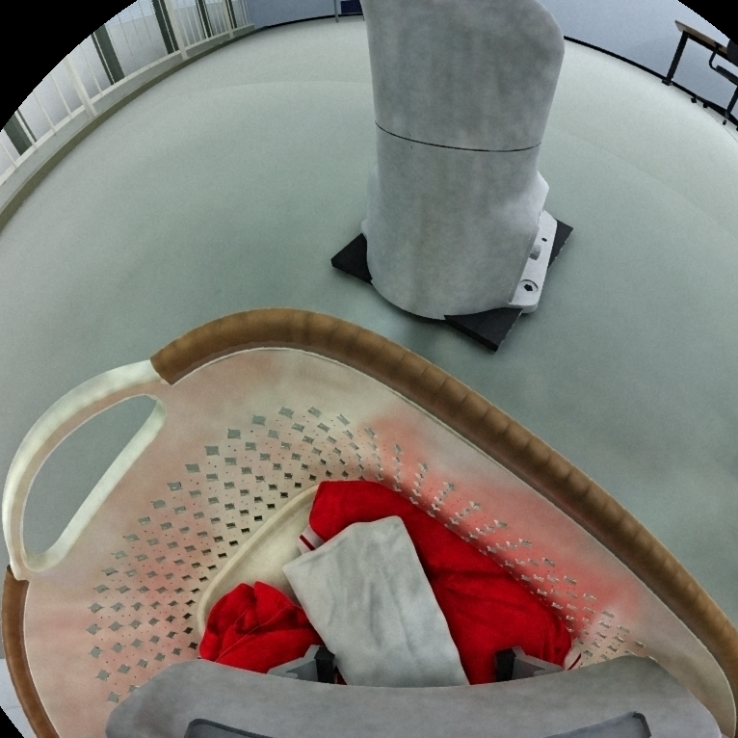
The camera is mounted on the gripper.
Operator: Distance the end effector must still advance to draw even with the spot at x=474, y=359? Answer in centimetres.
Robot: ~8.7 centimetres
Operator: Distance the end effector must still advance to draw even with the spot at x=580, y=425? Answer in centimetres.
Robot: ~7.6 centimetres
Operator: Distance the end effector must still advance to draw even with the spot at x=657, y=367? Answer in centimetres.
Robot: ~8.8 centimetres
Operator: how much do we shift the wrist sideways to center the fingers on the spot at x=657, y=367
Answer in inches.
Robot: right 9.2 inches
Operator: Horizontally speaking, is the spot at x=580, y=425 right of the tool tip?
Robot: yes
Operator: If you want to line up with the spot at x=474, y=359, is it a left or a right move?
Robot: right
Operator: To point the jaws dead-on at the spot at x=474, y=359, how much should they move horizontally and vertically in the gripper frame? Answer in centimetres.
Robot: right 4.9 centimetres, then up 18.6 centimetres
